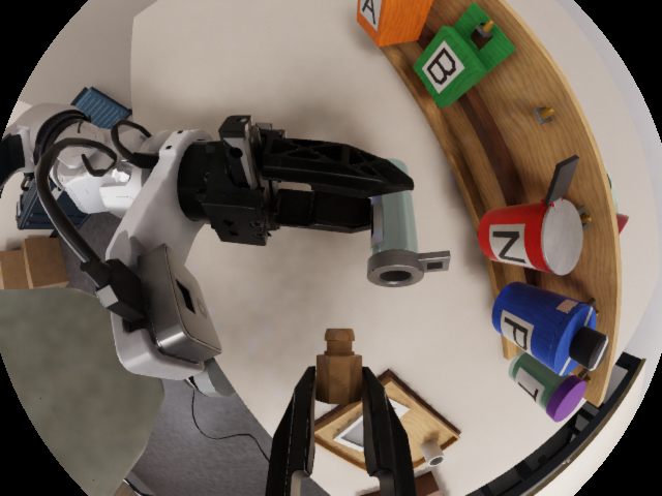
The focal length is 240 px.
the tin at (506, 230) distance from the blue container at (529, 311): 5.8cm
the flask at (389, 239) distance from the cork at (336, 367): 6.1cm
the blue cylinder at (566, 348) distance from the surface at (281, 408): 27.4cm
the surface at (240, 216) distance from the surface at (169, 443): 199.9cm
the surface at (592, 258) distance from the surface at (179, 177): 25.8cm
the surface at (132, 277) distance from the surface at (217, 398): 131.4cm
